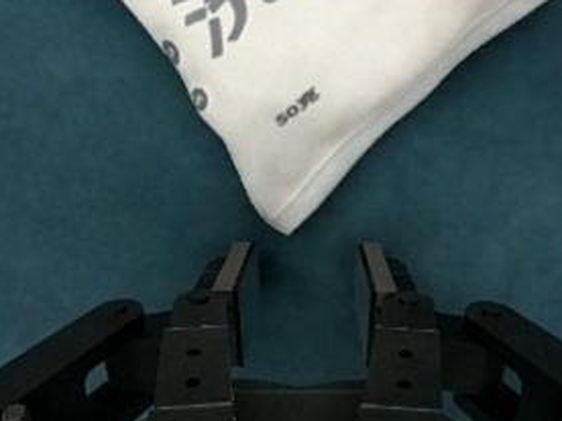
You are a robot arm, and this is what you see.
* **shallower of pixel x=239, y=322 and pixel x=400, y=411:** pixel x=400, y=411
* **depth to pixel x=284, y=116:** 12.7 centimetres
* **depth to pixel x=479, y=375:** 10.5 centimetres
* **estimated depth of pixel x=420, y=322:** 10.4 centimetres
